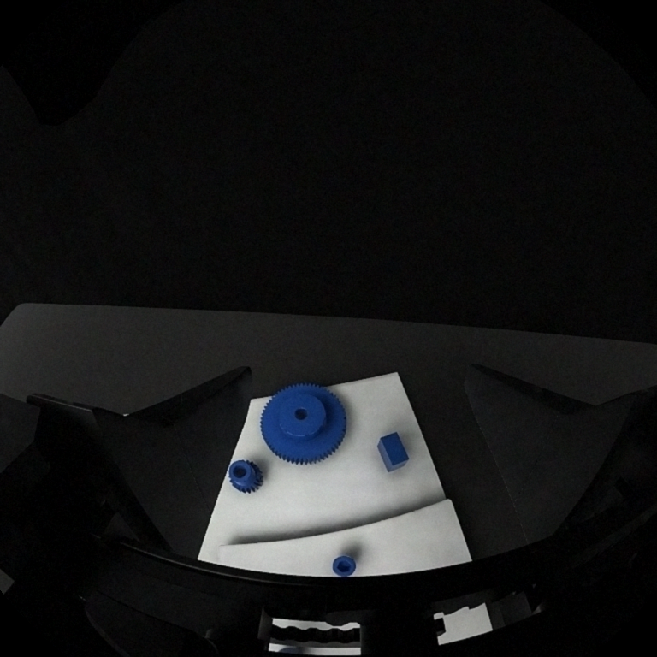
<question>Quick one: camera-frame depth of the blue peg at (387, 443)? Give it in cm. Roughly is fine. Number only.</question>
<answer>17</answer>
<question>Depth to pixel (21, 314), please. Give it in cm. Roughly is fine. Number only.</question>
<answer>32</answer>
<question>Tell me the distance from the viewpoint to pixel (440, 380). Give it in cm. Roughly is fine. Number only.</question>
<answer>24</answer>
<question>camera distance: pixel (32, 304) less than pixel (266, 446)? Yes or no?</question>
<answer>No</answer>
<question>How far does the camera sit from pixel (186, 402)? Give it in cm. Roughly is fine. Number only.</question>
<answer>7</answer>
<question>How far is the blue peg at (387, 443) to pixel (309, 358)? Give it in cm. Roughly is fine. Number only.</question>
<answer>11</answer>
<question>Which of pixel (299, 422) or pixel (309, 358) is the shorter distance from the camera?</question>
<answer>pixel (299, 422)</answer>
